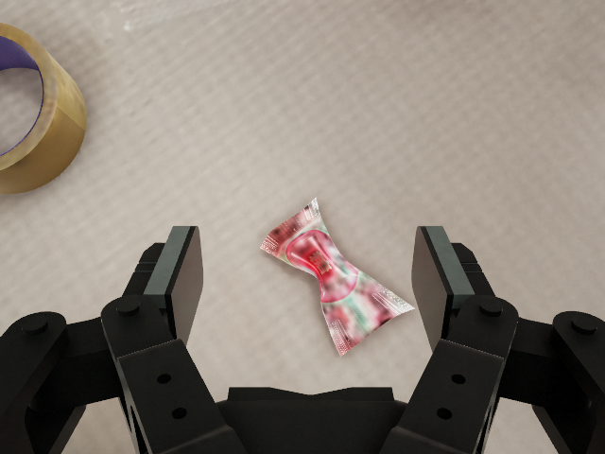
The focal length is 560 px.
<question>Estimate the camera's range to the red candy packet at <360, 314>.</question>
<answer>33.1 cm</answer>
<question>Is the surface at <121, 325> nearer the camera than the tan tape roll at <65, 106>, or is it the reverse?</question>
<answer>The surface at <121, 325></answer>
<question>In this photo, does the surface at <214, 408> lie less than 5 cm from the point the shot was taken from?</question>
<answer>No</answer>
<question>Say which is more distant from the camera: the surface at <185, 245> or the surface at <52, 427>.</question>
<answer>The surface at <185, 245></answer>
